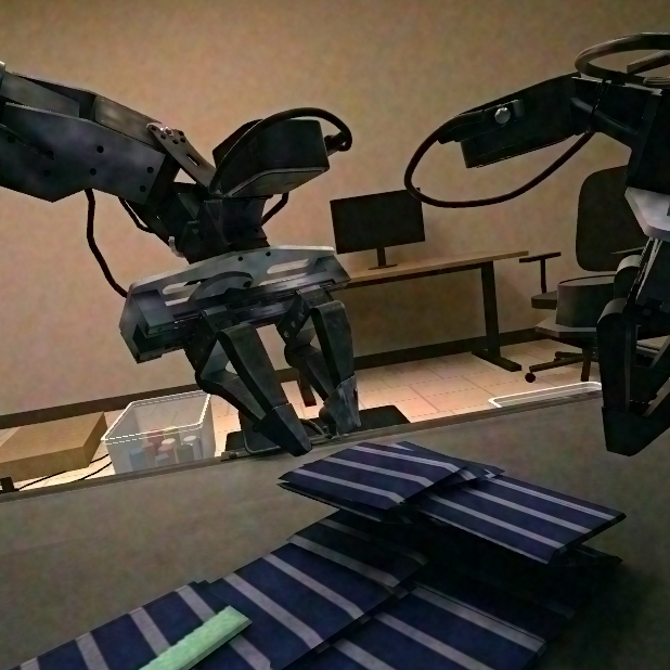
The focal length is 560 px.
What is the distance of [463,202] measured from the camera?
34.1 cm

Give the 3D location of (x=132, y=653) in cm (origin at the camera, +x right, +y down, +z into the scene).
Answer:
(-9.2, 14.5, 24.2)

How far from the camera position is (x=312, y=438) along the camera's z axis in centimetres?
54.4

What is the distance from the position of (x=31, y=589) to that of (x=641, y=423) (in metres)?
0.36

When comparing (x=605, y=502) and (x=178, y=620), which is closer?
(x=178, y=620)

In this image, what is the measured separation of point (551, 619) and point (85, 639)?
219 millimetres

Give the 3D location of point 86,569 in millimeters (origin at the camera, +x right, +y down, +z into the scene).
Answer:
(-164, 155, 353)

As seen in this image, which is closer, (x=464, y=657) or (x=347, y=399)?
(x=464, y=657)

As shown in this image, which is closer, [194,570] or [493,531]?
[493,531]

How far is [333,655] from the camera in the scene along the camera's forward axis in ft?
0.80

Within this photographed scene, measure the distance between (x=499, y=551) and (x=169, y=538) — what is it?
22.1 cm

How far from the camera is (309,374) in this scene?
13.99 inches

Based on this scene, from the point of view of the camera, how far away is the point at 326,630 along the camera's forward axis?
25.0 cm

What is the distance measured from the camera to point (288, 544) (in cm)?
32.8

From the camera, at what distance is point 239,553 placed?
350 mm

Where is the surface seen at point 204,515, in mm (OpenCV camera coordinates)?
(-99, 136, 410)

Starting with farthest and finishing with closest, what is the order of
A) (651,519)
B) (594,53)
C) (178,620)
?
1. (651,519)
2. (178,620)
3. (594,53)

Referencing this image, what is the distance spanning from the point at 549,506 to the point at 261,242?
0.713ft

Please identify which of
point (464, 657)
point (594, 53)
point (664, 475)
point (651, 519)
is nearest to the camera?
point (594, 53)

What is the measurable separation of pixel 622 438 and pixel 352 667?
0.523 feet

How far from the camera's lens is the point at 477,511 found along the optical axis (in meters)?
0.29

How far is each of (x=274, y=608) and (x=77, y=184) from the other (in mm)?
287

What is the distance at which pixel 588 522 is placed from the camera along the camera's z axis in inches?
10.96
